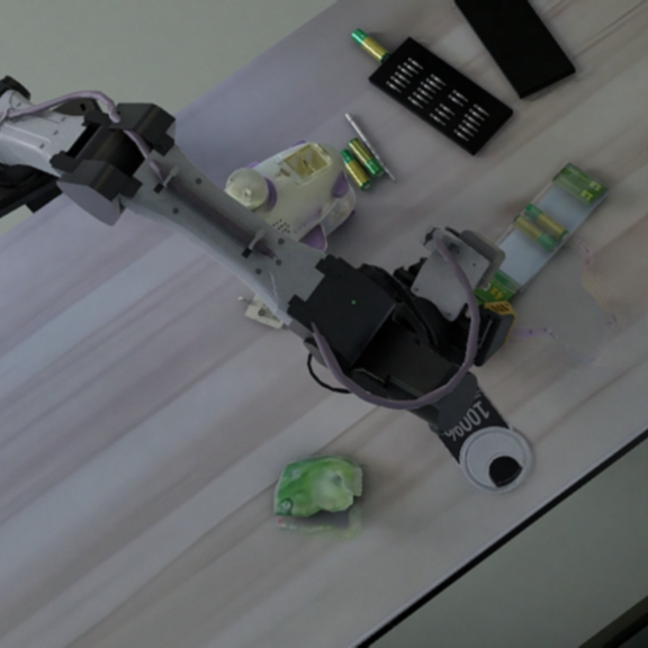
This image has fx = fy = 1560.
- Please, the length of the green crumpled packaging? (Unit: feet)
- 0.3 ft
